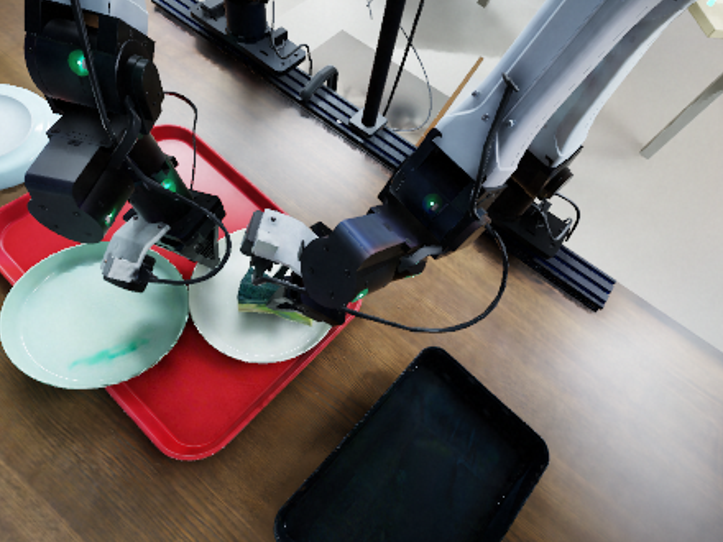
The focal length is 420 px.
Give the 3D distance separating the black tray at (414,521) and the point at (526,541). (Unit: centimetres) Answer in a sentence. Measured point to point, the black tray at (414,521) and the point at (526,541) are 13.2 cm apart.
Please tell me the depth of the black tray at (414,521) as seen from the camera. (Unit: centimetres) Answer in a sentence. Looking through the camera, the black tray at (414,521) is about 43.4 cm away.
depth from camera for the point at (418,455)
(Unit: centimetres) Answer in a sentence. The point at (418,455) has a depth from the camera of 46.5 cm.
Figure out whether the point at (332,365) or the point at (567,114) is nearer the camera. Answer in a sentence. Of the point at (567,114) and the point at (332,365), the shallower in depth is the point at (567,114).
